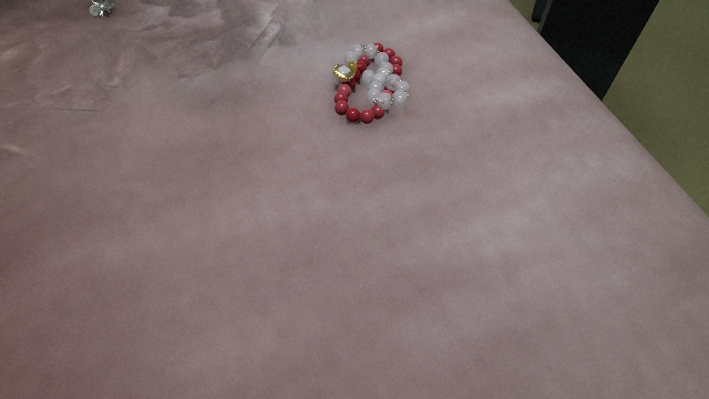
Prompt: What's the depth to the red bead bracelet @ (352, 112)? (in mm) Tell me briefly.
Response: 329 millimeters, roughly.

Prompt: Would you say the silver jewellery @ (104, 6) is behind the white bead bracelet @ (402, 92), depth-wise, from the camera's view?
Response: yes

Prompt: distance from camera to point (133, 263)? (in mm) Tell me briefly.
Response: Looks like 270 millimeters.

